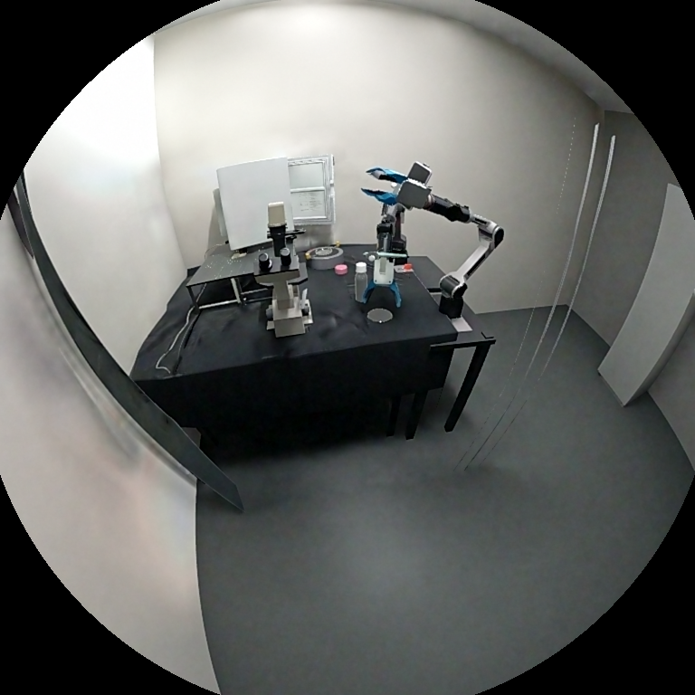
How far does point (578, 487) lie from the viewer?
90.1 cm

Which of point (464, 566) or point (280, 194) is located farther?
point (280, 194)

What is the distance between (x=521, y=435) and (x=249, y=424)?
1.693 m

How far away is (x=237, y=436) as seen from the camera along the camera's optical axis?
137.3 cm

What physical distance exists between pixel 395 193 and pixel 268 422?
1370 millimetres

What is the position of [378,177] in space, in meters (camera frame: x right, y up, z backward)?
(0.076, 0.415, -0.526)

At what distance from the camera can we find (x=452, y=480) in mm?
1122

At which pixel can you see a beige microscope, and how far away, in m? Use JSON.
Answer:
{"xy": [281, 315], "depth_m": 0.843}

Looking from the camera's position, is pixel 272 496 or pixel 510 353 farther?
pixel 510 353

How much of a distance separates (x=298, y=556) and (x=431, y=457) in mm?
847

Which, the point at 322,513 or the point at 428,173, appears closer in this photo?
the point at 428,173

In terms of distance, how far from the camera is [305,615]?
0.635 metres

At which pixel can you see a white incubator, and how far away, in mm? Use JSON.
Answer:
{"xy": [300, 191], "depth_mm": 1303}

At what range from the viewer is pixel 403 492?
1.101 metres

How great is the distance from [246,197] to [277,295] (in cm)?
65.2

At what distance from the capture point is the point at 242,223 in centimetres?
108.5

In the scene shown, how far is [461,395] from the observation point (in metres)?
1.155

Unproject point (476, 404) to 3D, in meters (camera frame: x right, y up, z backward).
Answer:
(0.834, -0.372, -1.479)

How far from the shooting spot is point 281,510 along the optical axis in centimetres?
104.1
